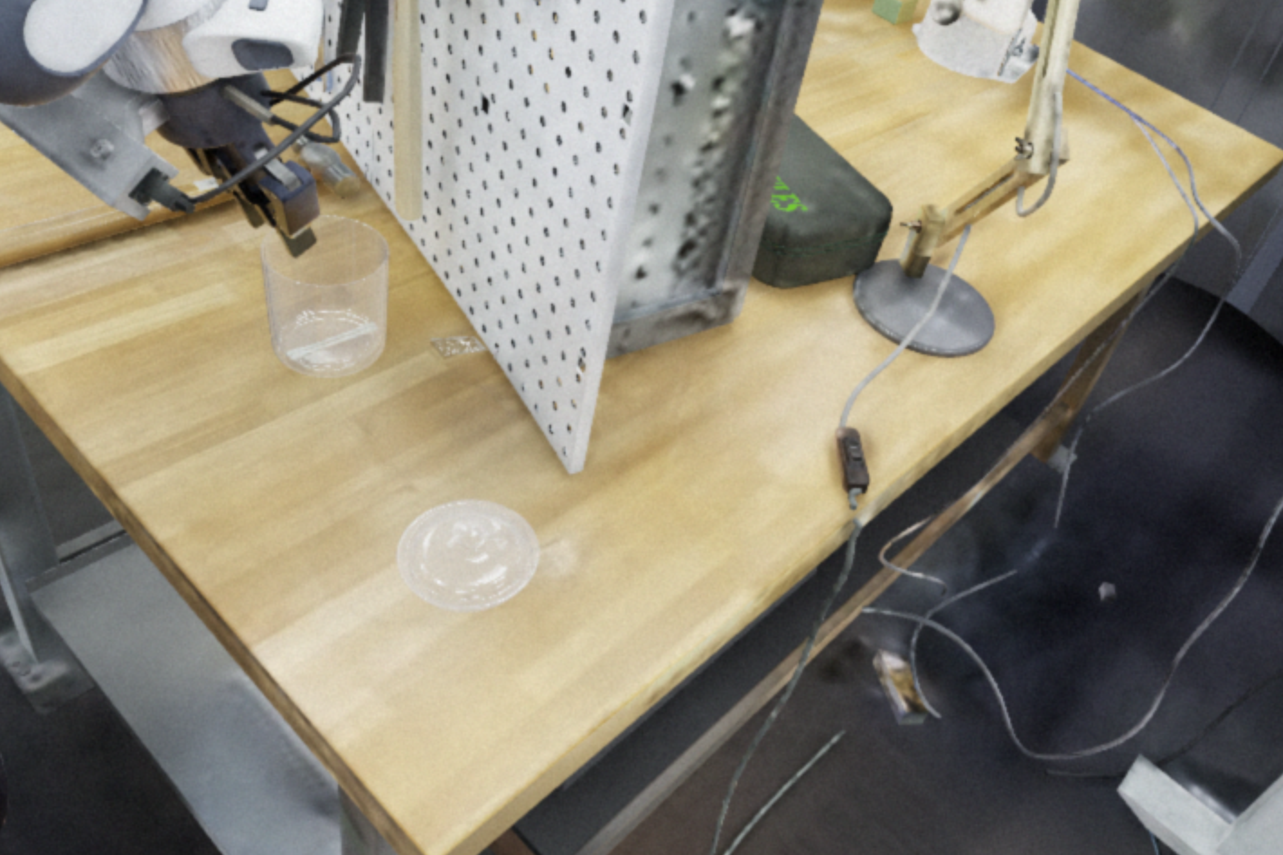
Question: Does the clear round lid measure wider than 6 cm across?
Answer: yes

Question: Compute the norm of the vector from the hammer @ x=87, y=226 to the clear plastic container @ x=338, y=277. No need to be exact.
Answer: 21 cm

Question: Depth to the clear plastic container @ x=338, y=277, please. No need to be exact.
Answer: 87 cm

